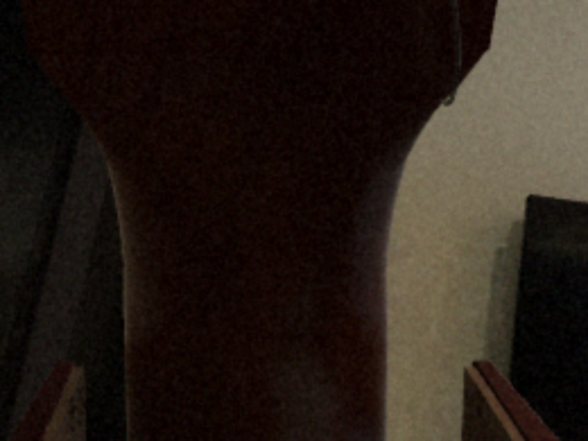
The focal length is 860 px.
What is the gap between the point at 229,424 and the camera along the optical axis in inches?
6.47

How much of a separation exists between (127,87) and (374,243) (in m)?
0.05

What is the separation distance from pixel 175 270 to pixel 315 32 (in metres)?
0.05

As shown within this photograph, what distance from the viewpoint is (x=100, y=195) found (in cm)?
162.2

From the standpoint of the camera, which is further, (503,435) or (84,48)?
(503,435)

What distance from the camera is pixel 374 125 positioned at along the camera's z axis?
142mm

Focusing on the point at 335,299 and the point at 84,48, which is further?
the point at 335,299

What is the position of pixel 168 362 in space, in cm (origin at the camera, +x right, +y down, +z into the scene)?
(-2.3, 2.6, 16.3)

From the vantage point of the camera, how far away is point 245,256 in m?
0.15

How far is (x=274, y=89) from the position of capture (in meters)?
0.14

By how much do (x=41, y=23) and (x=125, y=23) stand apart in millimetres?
13

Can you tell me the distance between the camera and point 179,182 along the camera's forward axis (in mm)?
145

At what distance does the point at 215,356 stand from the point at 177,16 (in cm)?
6.4

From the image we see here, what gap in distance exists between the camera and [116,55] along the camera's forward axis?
130 millimetres

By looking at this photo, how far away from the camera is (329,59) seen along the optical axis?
13.4 cm

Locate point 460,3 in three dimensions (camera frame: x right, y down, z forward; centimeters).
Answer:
(2.5, -3.3, 13.0)

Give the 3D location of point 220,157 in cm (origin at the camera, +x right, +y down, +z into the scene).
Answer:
(-1.2, -1.1, 14.3)

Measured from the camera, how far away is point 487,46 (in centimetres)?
13.4

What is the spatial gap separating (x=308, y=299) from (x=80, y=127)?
1379 millimetres

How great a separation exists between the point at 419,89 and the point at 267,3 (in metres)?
0.03
